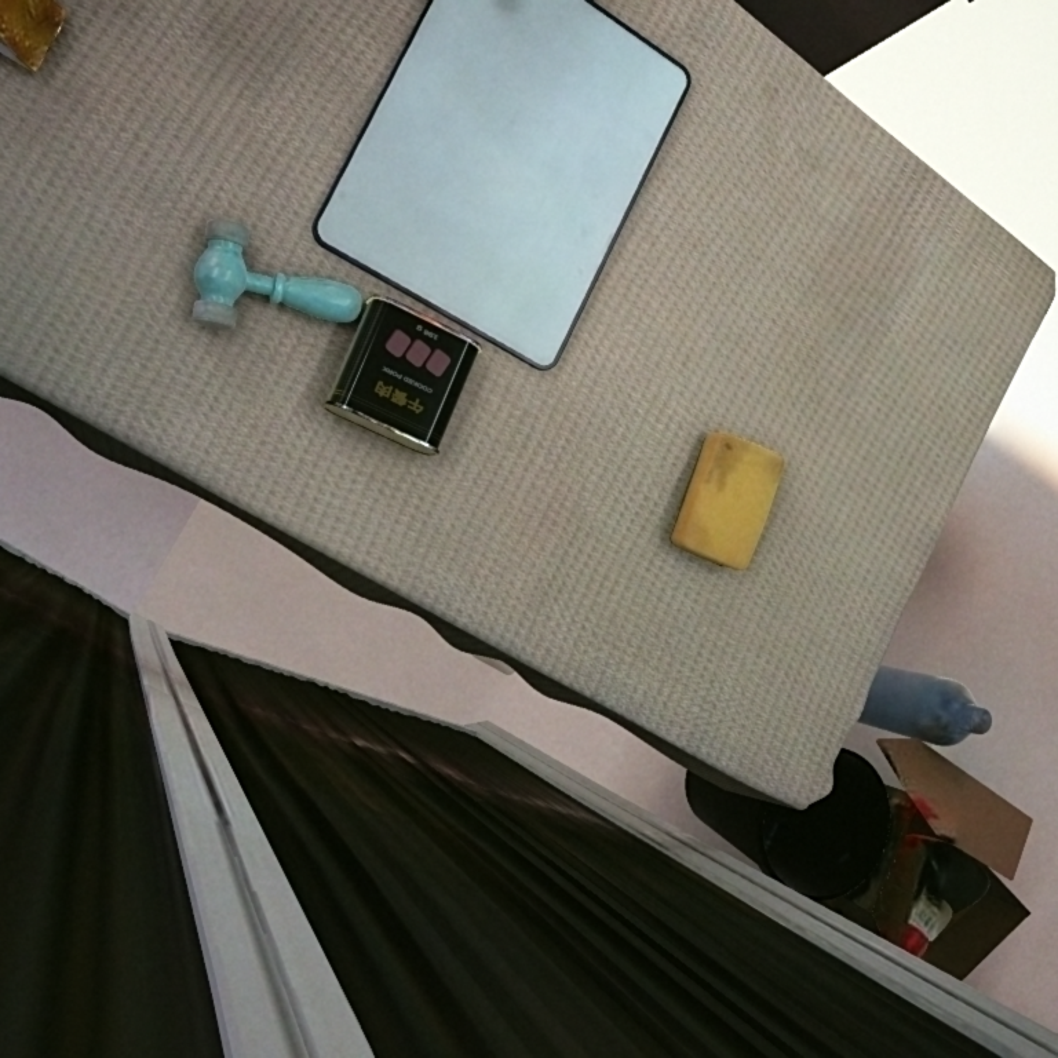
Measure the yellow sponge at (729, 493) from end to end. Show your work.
True size ≈ 10.9 cm
Edges: (707, 560), (747, 441)
Apparent size = √((747 - 707)² + (560 - 441)²) = 126 px
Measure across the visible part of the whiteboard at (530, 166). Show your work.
True size ≈ 22.8 cm
Edges: (380, 89), (627, 217)
Apparent size = √((627 - 380)² + (217 - 89)²) = 278 px
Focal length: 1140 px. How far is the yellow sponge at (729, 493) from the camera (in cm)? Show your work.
Distance = focal length · true size / apparent size = 1140 · 10.9 / 126 = 98.6 cm
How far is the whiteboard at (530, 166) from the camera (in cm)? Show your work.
Distance = focal length · true size / apparent size = 1140 · 22.8 / 278 = 93.5 cm
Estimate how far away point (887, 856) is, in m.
1.624
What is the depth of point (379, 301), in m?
0.867
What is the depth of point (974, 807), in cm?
165.4
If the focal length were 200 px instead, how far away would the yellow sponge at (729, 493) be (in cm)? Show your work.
Distance = focal length · true size / apparent size = 200 · 10.9 / 126 = 17.3 cm
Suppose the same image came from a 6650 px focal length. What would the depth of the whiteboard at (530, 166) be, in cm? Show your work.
Distance = focal length · true size / apparent size = 6650 · 22.8 / 278 = 545.4 cm
